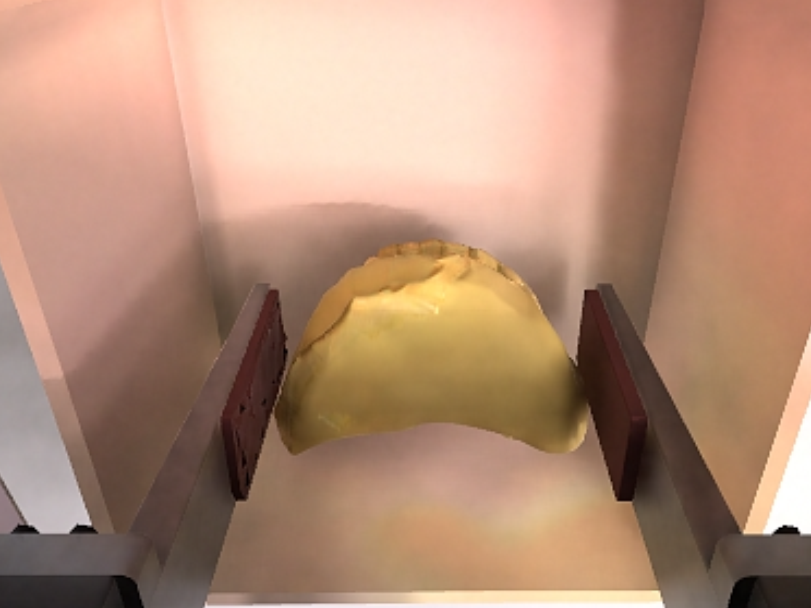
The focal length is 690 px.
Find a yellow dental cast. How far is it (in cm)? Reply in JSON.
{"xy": [358, 360], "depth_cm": 14.1}
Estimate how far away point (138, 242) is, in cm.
14.2
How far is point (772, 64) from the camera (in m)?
0.12
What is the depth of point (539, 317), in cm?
14.1
